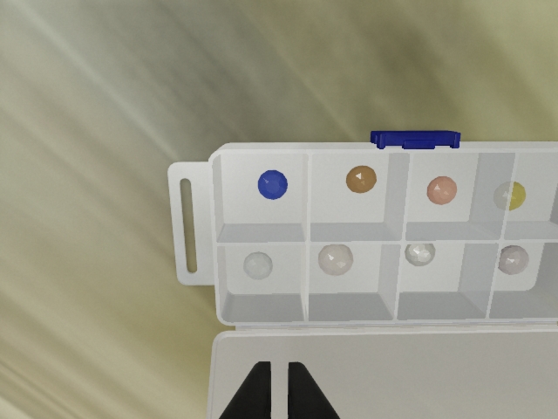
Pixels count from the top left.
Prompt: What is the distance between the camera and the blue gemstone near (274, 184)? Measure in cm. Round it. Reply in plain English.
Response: The depth is 13 centimeters.

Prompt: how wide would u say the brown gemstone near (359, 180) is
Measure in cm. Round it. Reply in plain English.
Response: That'd be about 1 centimeter.

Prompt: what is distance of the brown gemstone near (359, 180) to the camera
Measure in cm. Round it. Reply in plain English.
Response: 13 centimeters, roughly.

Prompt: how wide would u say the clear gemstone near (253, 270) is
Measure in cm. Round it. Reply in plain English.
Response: Approximately 1 centimeter.

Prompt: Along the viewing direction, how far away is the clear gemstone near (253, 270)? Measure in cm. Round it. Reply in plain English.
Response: 14 centimeters from the camera.

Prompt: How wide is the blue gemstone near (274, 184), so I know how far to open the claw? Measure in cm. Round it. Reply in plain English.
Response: My estimate is 1 centimeter.

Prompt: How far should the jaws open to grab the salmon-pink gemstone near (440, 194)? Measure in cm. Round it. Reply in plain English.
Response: Around 1 centimeter across.

